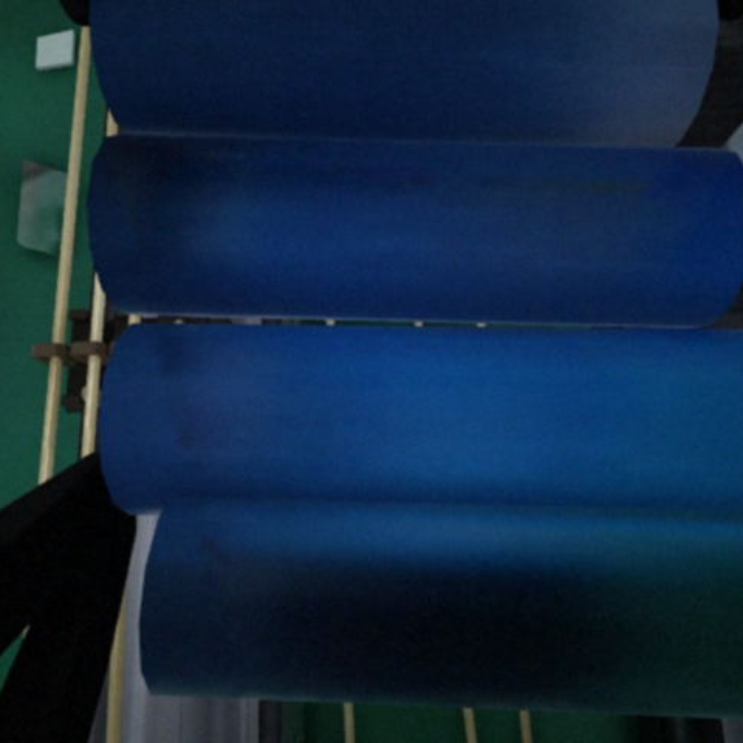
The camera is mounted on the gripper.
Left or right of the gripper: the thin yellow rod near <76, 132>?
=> left
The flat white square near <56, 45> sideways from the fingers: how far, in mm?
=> 141 mm left
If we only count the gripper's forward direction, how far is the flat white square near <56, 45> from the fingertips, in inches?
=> 9.0 in
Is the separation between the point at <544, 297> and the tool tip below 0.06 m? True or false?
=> true
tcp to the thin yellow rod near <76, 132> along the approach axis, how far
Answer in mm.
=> 113 mm
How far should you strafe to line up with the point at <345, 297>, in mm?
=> 15 mm left
